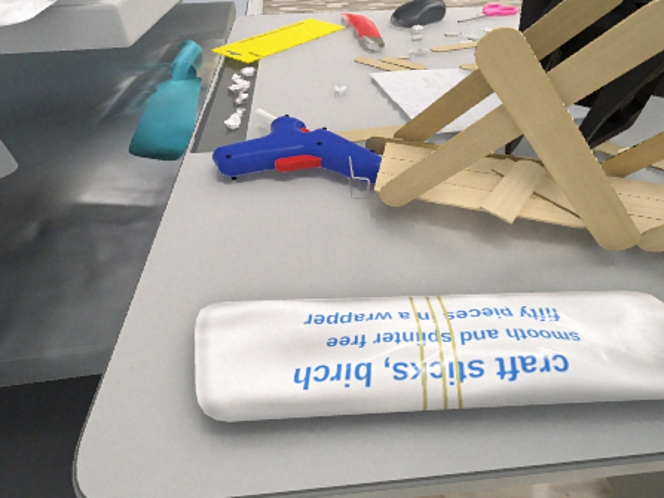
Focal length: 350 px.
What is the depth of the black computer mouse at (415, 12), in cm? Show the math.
True size ≈ 9.1 cm
Endpoints: (390, 17), (445, 8)
Apparent size = √((445 - 390)² + (17 - 8)²) = 56 px
Depth = focal length × true size / apparent size = 350 × 9.1 / 56 = 56.9 cm
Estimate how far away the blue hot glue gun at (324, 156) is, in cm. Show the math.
True size ≈ 10.8 cm
Endpoints: (237, 142), (380, 165)
Apparent size = √((380 - 237)² + (165 - 142)²) = 145 px
Depth = focal length × true size / apparent size = 350 × 10.8 / 145 = 26.1 cm
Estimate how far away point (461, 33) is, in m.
0.530
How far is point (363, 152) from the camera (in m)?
0.249
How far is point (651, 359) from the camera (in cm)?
14.1
